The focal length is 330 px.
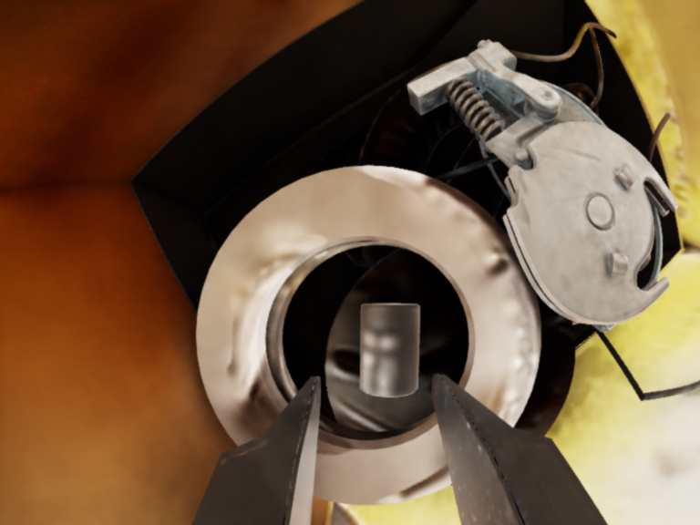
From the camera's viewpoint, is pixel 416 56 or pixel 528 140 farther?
pixel 416 56

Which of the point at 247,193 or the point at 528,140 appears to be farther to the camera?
the point at 247,193

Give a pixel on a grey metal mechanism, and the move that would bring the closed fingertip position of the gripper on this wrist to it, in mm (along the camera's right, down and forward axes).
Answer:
[576, 228], offset (53, -39, -5)

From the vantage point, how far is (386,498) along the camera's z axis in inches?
3.15

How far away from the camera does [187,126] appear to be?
9.7cm

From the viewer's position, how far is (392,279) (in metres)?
0.101

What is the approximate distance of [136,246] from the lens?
0.093 metres

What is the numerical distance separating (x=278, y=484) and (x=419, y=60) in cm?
18.5

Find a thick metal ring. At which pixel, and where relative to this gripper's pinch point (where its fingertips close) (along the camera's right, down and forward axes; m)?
(283, 378), offset (-0.027, 0.006, 0.019)

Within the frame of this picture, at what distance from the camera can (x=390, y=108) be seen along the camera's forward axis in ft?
0.397

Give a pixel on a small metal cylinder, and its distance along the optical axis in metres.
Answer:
[396,360], 0.082 metres

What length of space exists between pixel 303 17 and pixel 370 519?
198 millimetres

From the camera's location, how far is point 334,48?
108mm

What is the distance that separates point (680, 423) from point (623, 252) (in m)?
0.072

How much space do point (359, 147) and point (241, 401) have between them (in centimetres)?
11.4

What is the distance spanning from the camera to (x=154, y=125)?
0.273ft

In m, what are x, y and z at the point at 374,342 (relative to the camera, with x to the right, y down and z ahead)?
(0.006, 0.021, 0.084)

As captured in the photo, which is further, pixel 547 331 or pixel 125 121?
pixel 547 331

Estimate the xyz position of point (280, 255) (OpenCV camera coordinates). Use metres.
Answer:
(-0.020, -0.002, 0.091)

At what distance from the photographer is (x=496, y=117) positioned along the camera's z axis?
0.269 ft
